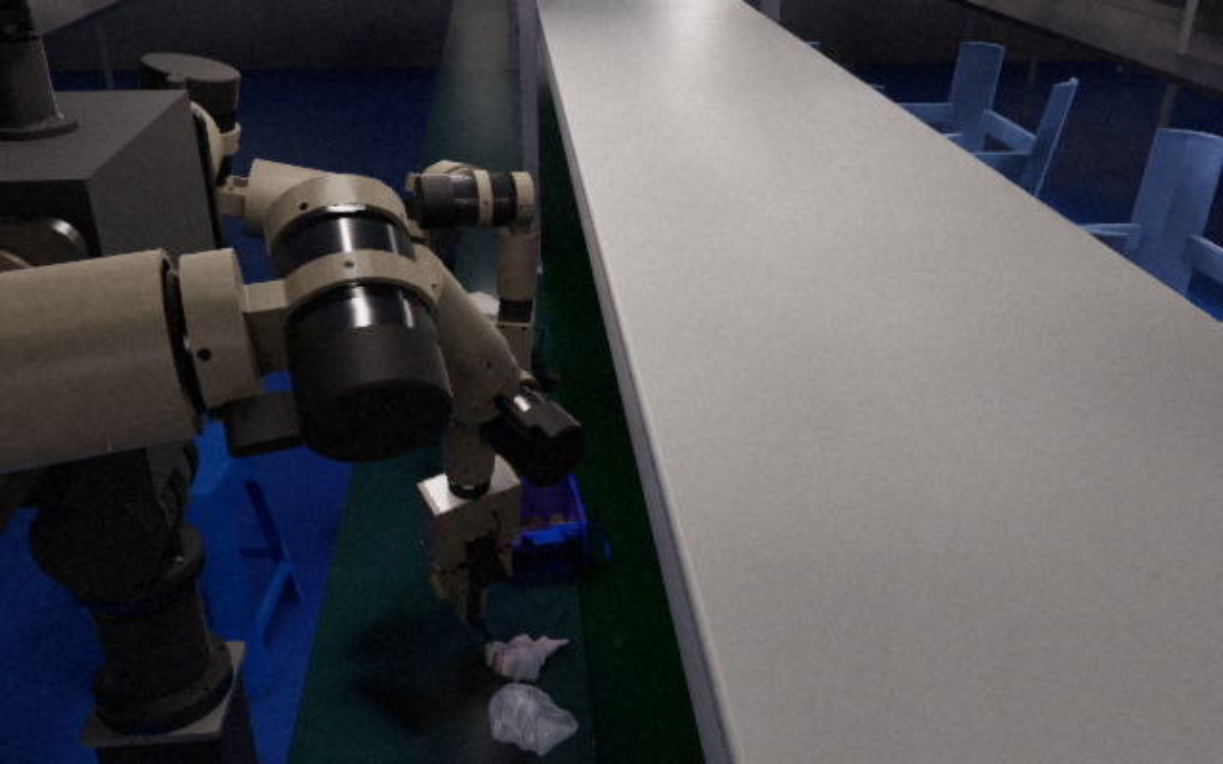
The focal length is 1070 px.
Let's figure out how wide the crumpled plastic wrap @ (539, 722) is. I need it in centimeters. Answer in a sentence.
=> I'd put it at 8.8cm.
